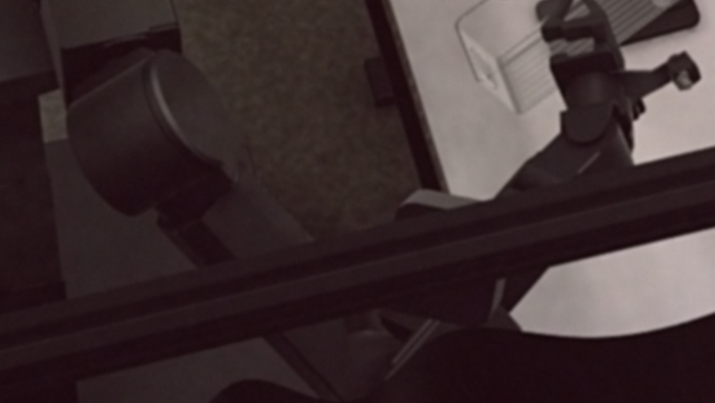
**Depth to the spot at pixel (152, 36), please.
A: 6.81 m
B: 11.76 m
C: 20.29 m
D: 3.95 m**
D

**Please tell me the depth of the spot at pixel (475, 318) as seen from the camera.
A: 6.69 m
B: 4.38 m
C: 2.87 m**
C

**Compare the depth of the spot at pixel (363, 337) and the spot at pixel (688, 331); which is closer to the camera?
A: the spot at pixel (688, 331)
B: the spot at pixel (363, 337)**
A

**From this vantage point, how far off is the spot at pixel (2, 48)?
A: 8.94 m
B: 1.85 m
C: 4.07 m**
C

